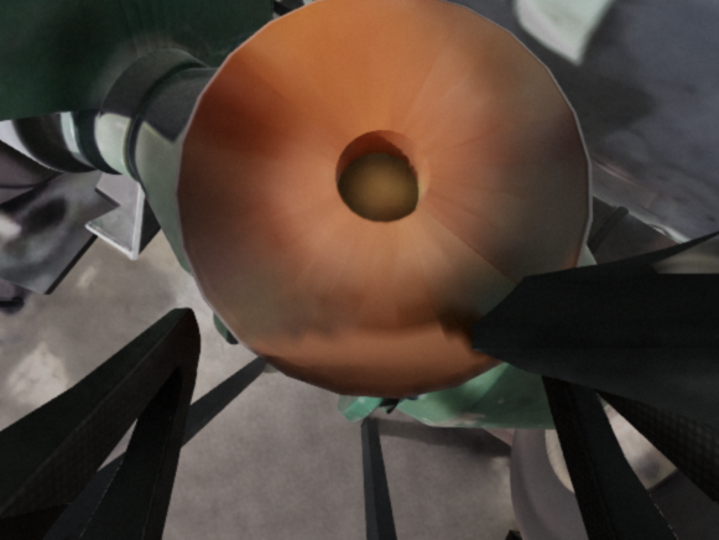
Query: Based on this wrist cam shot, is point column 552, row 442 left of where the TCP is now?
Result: nope
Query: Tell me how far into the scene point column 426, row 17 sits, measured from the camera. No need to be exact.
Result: about 9 cm
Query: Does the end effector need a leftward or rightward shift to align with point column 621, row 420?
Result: right
